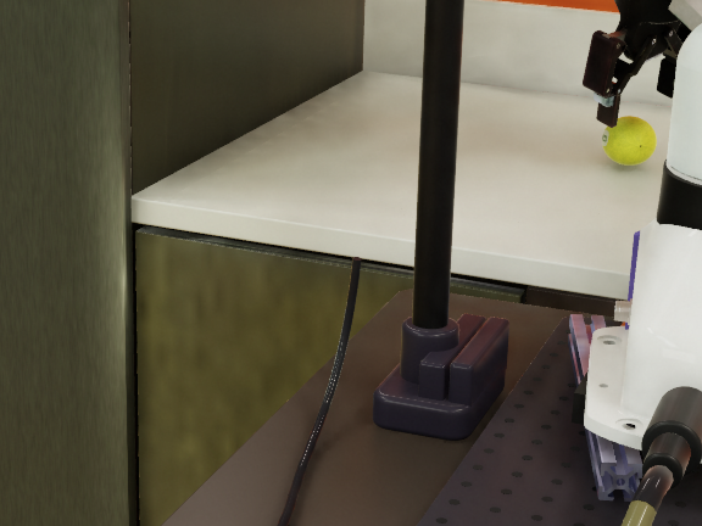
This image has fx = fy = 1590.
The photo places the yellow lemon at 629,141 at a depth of 1.60 metres.
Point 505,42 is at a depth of 1.93 metres.
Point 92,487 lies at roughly 1.58 metres from the camera.
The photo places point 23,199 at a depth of 1.50 metres.
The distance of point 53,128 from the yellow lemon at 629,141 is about 0.57 metres.
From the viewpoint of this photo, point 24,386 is 1.57 metres away.
